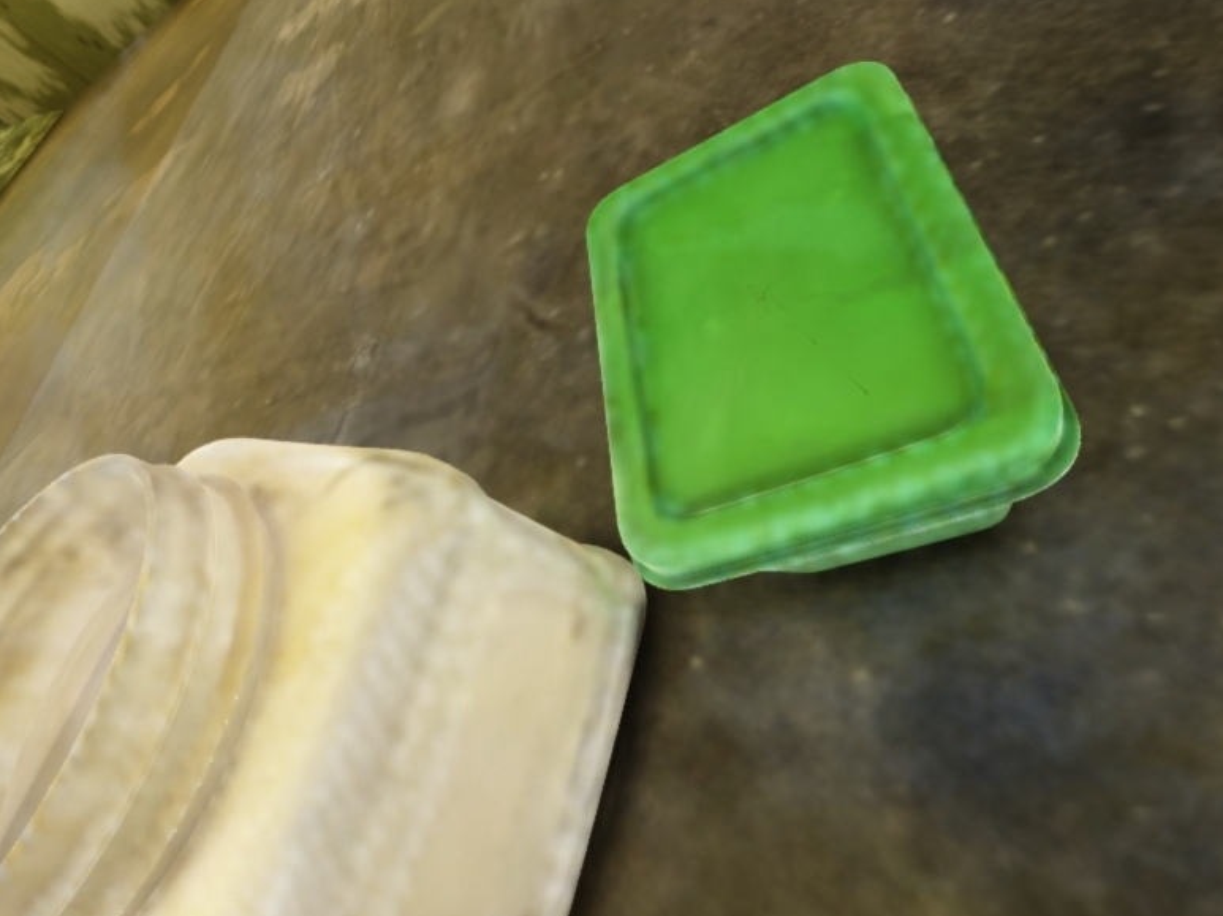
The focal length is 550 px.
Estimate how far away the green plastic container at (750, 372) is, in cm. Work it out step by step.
Real span: about 8.0 cm
Opposite edges: (610, 450), (991, 252)
Span in the image = sqrt((991 - 610)^2 + (450 - 252)^2) = 429 px
Distance = focal length * real span / span in the image = 550 * 8.0 / 429 = 10.3 cm
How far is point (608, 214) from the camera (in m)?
0.147
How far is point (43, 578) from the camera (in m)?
0.116
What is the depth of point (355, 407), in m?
0.304
